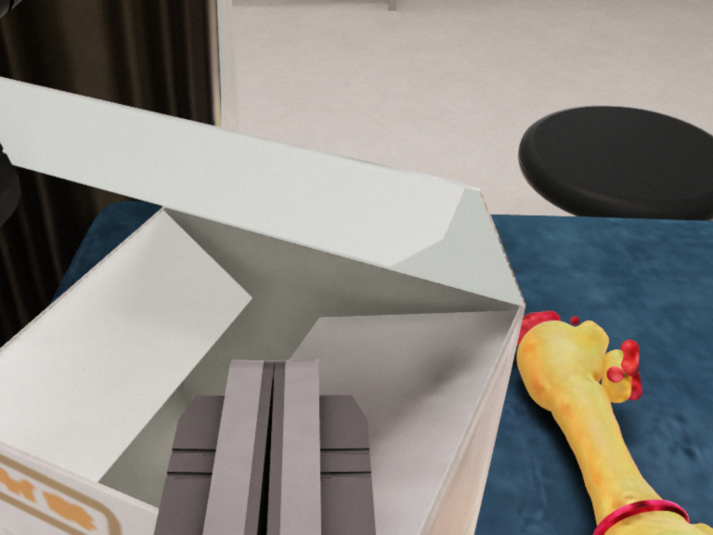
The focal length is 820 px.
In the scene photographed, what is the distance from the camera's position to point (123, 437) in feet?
0.53

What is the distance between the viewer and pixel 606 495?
1.199ft

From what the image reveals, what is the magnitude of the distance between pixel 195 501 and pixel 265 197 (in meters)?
0.05

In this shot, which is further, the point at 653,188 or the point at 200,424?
the point at 653,188

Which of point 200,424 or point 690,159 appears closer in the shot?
point 200,424

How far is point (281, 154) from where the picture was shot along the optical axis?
0.422 feet

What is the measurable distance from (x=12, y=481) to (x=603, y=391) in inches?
12.51

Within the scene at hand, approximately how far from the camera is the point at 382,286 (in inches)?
8.28

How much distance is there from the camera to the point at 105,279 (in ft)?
0.66

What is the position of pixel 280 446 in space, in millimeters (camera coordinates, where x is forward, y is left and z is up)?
(110, 10, -24)

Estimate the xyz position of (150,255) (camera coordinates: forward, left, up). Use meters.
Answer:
(0.209, 0.053, 0.003)

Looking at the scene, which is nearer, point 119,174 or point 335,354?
point 119,174

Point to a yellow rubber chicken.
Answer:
(554, 382)

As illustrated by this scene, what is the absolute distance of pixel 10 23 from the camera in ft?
1.70

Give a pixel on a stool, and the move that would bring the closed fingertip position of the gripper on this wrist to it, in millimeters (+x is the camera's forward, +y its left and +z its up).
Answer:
(584,139), offset (1166, -367, 224)

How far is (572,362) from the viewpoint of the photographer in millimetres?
422

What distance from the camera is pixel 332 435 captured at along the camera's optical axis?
117 mm

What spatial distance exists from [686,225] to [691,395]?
0.17 m

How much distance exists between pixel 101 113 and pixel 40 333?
0.224 ft
